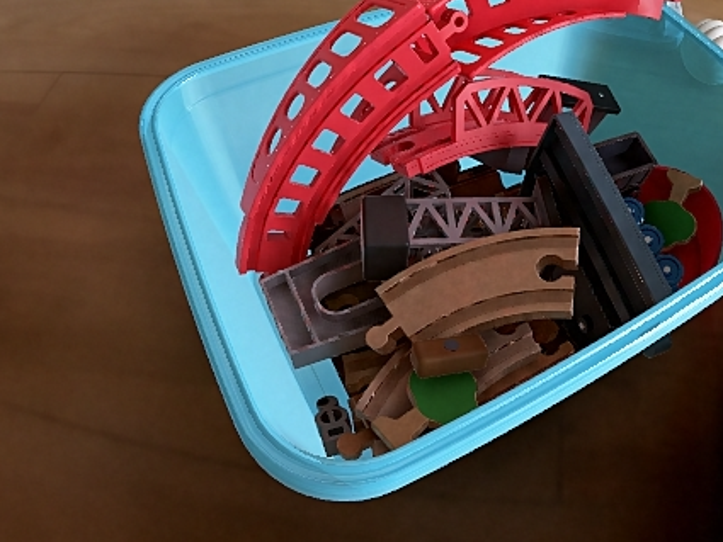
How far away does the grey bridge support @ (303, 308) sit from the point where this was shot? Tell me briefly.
Maybe 11.8 in.
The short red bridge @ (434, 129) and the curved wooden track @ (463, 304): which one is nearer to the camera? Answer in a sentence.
The curved wooden track is the nearer one.
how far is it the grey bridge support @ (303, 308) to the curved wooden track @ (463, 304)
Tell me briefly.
Around 3.2 in.
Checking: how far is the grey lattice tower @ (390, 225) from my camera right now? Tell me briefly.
11.2 in, roughly.
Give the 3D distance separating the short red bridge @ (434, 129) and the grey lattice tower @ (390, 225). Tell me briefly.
Around 2.8 in.
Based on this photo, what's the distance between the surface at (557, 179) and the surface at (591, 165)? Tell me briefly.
About 1.4 in apart.
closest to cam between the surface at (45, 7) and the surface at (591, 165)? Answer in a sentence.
The surface at (591, 165) is nearer.
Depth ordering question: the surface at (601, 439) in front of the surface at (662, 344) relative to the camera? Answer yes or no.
No
